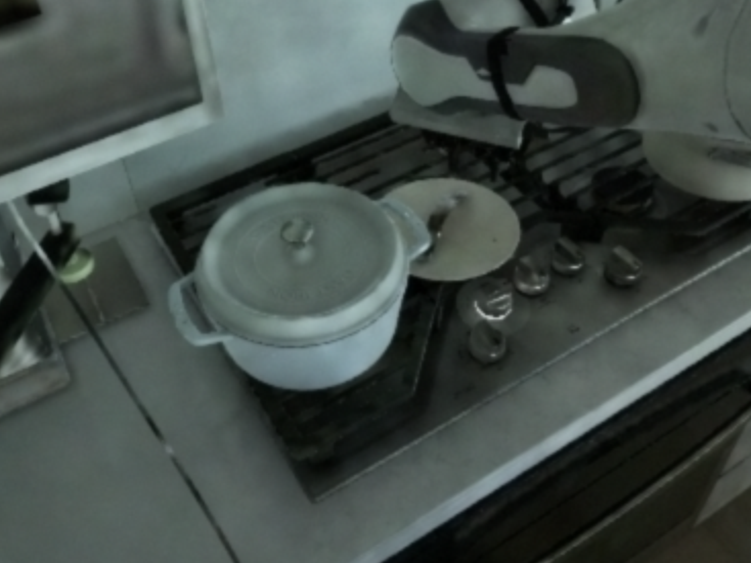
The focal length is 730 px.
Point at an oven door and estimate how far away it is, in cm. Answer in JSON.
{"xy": [573, 549], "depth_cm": 93.3}
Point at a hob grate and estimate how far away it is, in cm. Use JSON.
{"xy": [621, 222], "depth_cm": 97.5}
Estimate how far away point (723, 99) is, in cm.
39.4
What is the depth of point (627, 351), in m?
0.872
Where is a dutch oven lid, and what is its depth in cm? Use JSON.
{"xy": [254, 269], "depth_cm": 80.9}
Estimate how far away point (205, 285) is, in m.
0.787
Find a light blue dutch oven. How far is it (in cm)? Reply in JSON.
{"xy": [336, 367], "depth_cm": 77.8}
